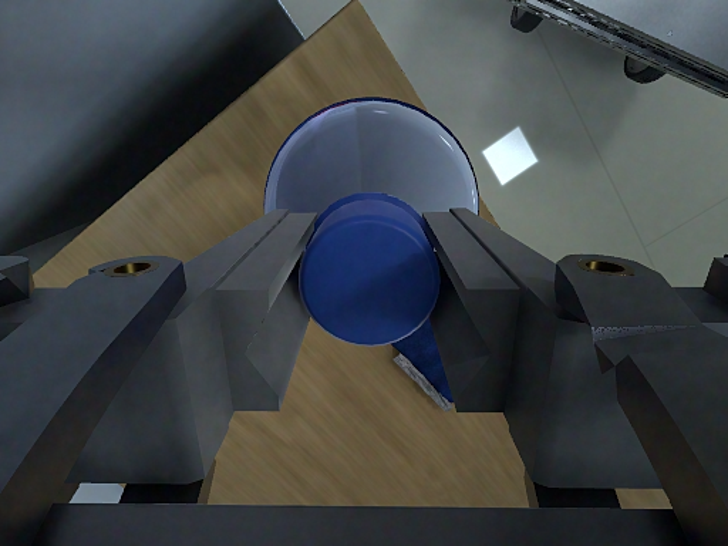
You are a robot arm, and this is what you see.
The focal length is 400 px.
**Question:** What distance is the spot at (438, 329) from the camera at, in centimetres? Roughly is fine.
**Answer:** Approx. 8 centimetres

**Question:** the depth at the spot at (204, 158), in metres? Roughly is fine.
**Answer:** Approx. 0.40 metres

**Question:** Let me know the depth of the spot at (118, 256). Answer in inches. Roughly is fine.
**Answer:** Approx. 17 inches

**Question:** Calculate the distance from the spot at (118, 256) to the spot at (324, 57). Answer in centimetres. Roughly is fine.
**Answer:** Approx. 30 centimetres

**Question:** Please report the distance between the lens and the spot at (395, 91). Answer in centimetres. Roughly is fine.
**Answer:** Approx. 38 centimetres

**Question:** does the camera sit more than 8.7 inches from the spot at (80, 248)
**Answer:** Yes

